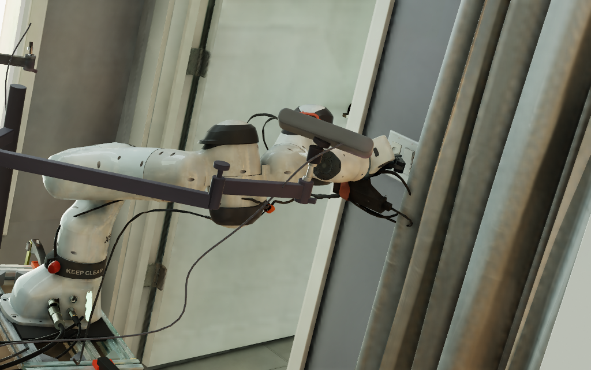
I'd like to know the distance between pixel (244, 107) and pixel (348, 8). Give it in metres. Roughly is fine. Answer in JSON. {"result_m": 0.5}
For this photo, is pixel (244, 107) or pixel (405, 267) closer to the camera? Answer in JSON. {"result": "pixel (405, 267)"}
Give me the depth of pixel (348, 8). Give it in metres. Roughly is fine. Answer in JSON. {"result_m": 4.1}
